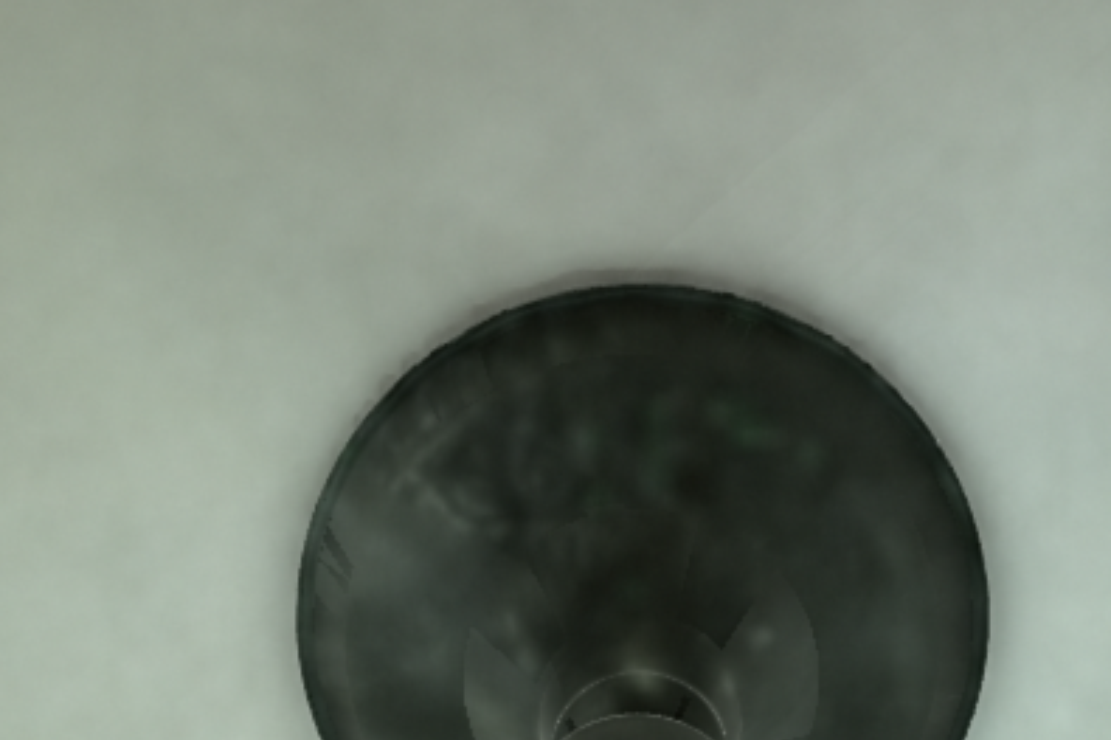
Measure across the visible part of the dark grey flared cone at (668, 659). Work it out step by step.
Real size ~ 9.4 cm
Endpoints: (298, 659), (987, 659)
Size in pixels = 987 - 298 = 689 px
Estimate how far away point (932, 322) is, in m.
0.23
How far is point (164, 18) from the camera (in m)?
0.23
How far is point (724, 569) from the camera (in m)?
0.21
